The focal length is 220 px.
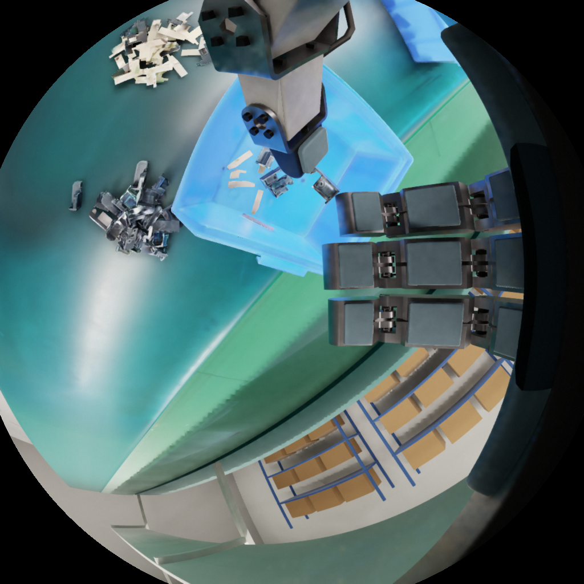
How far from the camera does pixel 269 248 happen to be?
138 mm

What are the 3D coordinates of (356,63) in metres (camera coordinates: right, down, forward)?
(0.060, -0.213, 0.116)

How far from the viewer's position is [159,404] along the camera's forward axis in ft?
0.970

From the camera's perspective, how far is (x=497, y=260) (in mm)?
68

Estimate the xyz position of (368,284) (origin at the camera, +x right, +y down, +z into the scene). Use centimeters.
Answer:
(3.9, -0.4, 10.6)

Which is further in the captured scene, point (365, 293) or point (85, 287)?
point (365, 293)

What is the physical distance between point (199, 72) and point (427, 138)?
288 millimetres

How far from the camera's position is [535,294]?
3.4 centimetres

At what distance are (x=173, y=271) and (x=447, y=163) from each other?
0.422 meters

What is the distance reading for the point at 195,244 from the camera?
7.01 inches

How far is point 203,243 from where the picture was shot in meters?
0.180

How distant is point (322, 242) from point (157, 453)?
0.800 meters

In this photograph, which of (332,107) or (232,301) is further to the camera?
(232,301)

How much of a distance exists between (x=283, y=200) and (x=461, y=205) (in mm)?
141

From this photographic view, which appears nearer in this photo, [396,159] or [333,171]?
[396,159]

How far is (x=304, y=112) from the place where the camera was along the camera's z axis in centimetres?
6.9

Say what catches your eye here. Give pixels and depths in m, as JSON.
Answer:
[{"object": "grey housing", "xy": [324, 190], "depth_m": 0.114}]

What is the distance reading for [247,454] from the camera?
2.527ft
